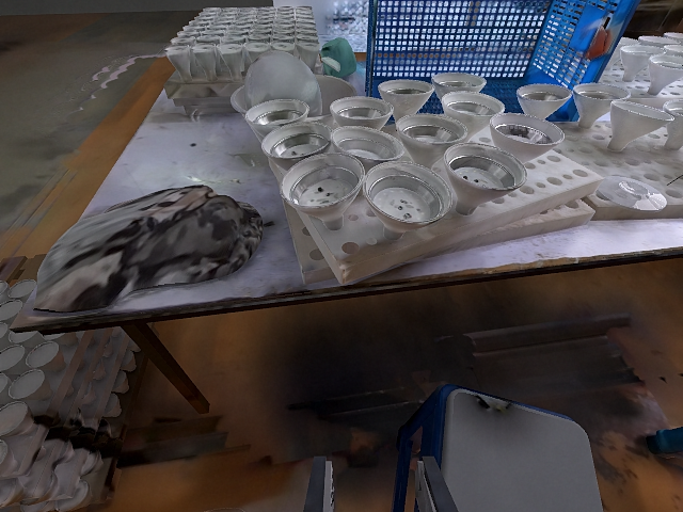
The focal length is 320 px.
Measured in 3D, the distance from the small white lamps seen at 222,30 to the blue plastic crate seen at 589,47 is 1.014 m.
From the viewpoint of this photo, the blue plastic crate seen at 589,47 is 0.852 m away.
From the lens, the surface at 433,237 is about 0.490 m away.
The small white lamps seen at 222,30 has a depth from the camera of 0.945 m.
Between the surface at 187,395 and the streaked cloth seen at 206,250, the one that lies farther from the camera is the surface at 187,395.
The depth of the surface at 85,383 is 0.871 m.
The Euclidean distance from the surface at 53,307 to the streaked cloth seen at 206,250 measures 0.227 m.
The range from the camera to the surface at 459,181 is 0.449 m.
